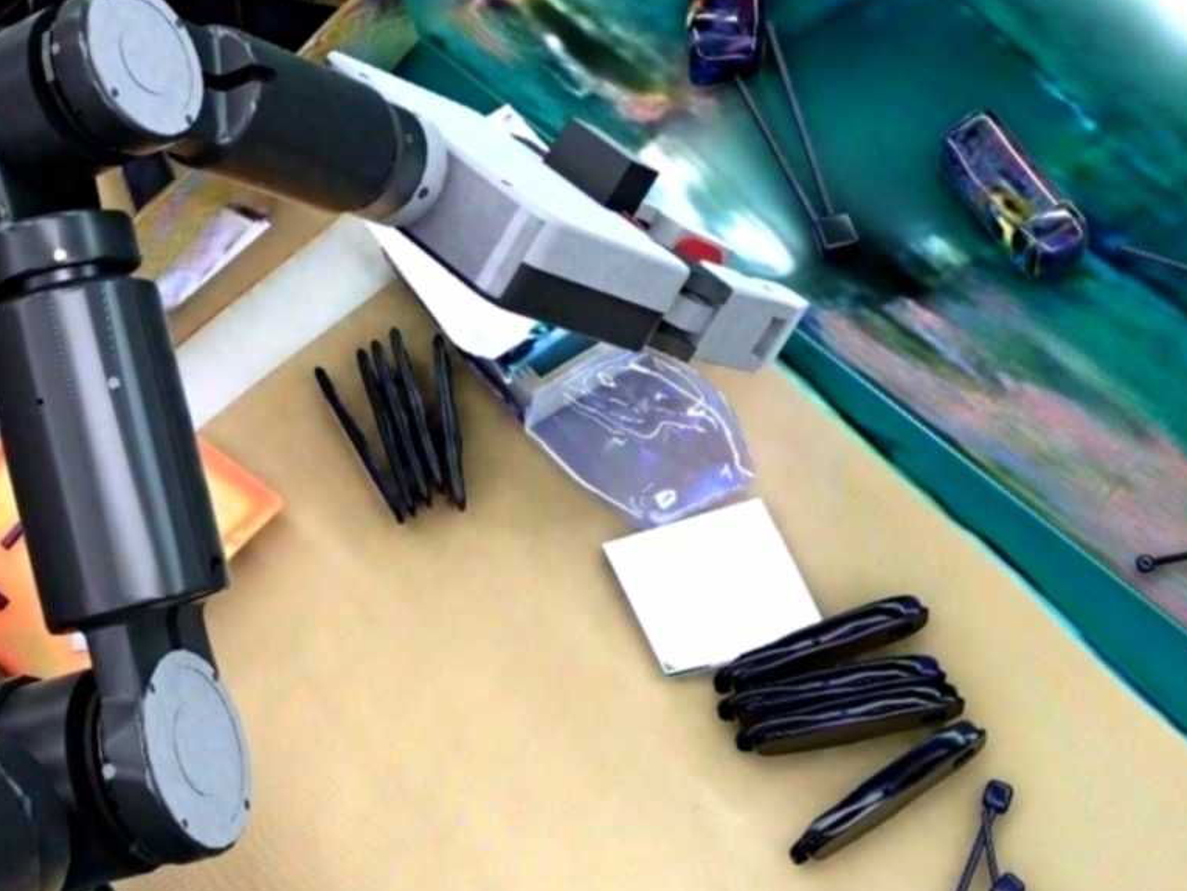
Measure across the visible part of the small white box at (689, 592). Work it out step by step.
True size ≈ 8.2 cm
Edge pixels: (636, 618), (786, 547)
Size in the image = √((786 - 636)² + (618 - 547)²) = 166 px
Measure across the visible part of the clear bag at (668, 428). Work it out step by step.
True size ≈ 8.8 cm
Edge pixels: (567, 474), (726, 402)
Size in the image = √((726 - 567)² + (474 - 402)²) = 175 px
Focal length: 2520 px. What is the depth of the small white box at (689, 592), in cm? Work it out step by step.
Depth = focal length · true size / size in the image = 2520 · 8.2 / 166 = 124.5 cm
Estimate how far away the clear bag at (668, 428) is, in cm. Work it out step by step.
Depth = focal length · true size / size in the image = 2520 · 8.8 / 175 = 126.7 cm
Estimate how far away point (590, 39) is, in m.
1.415
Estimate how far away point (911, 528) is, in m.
1.234
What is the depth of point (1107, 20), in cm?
137.3
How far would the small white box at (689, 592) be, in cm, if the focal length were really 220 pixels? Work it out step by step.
Depth = focal length · true size / size in the image = 220 · 8.2 / 166 = 10.9 cm
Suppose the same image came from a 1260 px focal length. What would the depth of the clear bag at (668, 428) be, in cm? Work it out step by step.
Depth = focal length · true size / size in the image = 1260 · 8.8 / 175 = 63.4 cm
